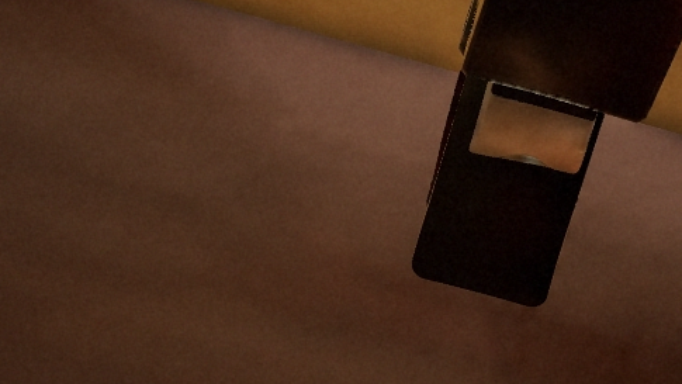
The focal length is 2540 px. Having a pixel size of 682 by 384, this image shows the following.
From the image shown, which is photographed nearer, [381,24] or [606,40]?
[606,40]

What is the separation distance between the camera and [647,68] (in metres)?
0.34

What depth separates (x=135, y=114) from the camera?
0.45m

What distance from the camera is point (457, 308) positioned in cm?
41.5

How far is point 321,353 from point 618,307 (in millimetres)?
66

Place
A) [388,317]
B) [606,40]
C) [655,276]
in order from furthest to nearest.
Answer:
[655,276] → [388,317] → [606,40]

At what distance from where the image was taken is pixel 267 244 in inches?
16.48

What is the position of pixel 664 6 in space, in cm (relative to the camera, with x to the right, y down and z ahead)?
(4.2, -2.4, 33.1)

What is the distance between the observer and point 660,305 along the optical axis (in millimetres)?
435

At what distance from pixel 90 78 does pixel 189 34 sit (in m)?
0.04

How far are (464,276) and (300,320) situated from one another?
0.088 feet

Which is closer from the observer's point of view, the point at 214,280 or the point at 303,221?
the point at 214,280

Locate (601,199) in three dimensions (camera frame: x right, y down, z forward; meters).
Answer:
(0.048, 0.001, 0.471)

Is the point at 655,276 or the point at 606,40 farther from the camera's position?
the point at 655,276

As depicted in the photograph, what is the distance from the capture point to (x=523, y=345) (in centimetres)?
40.9

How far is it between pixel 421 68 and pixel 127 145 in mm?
89

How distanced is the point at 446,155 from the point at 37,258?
6.6 cm

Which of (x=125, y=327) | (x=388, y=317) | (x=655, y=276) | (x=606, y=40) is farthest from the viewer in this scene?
(x=655, y=276)

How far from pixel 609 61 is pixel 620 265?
109 mm

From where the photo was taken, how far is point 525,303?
0.39 m

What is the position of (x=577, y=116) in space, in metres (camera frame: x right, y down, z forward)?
(0.034, -0.011, 0.366)

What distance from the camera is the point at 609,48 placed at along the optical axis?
0.34m

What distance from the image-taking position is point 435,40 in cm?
51.0
